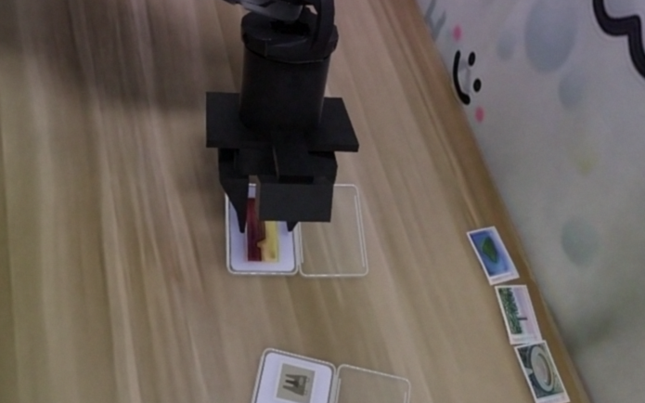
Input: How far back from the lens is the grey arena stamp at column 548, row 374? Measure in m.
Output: 0.498 m.
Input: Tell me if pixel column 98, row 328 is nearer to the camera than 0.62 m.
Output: Yes.
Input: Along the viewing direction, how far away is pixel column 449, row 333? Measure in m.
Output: 0.495 m.
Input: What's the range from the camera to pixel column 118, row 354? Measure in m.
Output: 0.423 m.
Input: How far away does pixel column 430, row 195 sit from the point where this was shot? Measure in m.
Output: 0.554 m.
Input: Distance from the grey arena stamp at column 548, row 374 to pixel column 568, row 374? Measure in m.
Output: 0.019 m.
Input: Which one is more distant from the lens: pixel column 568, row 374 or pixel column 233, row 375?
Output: Pixel column 568, row 374.
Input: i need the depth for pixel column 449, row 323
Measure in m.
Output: 0.499 m.
